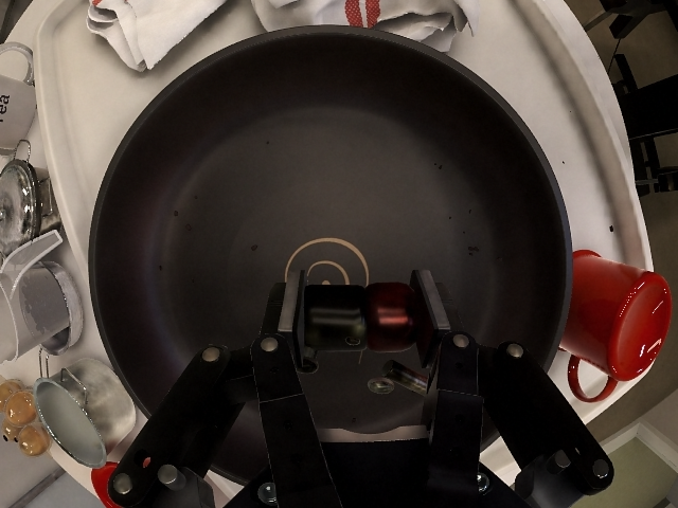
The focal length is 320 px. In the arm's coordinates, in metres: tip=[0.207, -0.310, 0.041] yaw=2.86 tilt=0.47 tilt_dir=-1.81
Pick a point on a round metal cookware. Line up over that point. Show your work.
Round metal cookware: pixel (34, 219)
Going straight down, the gripper lands at: (354, 260)
Gap right in the picture ~ -0.273 m
Gap up in the picture ~ 0.038 m
Picture right, in the arm's axes = (cos(yaw), sin(yaw)) = (cos(2.86), sin(2.86)) = (-0.961, 0.278)
Picture up, in the arm's axes = (-sin(yaw), cos(yaw)) = (-0.278, -0.961)
Move = gap right * picture right + gap up * picture up = -0.273 * (-0.961, 0.278) + 0.038 * (-0.278, -0.961) = (0.252, -0.112) m
Goal = tip + move = (0.207, -0.310) + (0.252, -0.112) = (0.459, -0.422) m
Distance to move = sqrt(0.252**2 + (-0.112)**2) = 0.276 m
Lined up before the move (within 0.02 m)? 0.276 >= 0.02, so no
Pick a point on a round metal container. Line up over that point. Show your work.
Round metal container: pixel (56, 348)
Going straight down, the gripper lands at: (354, 260)
Gap right in the picture ~ -0.304 m
Gap up in the picture ~ -0.095 m
Picture right, in the arm's axes = (cos(yaw), sin(yaw)) = (cos(2.86), sin(2.86)) = (-0.961, 0.278)
Picture up, in the arm's axes = (-sin(yaw), cos(yaw)) = (-0.278, -0.961)
Move = gap right * picture right + gap up * picture up = -0.304 * (-0.961, 0.278) + (-0.095) * (-0.278, -0.961) = (0.319, 0.007) m
Goal = tip + move = (0.207, -0.310) + (0.319, 0.007) = (0.526, -0.303) m
Distance to move = sqrt(0.319**2 + 0.007**2) = 0.319 m
Lined up before the move (within 0.02 m)? 0.319 >= 0.02, so no
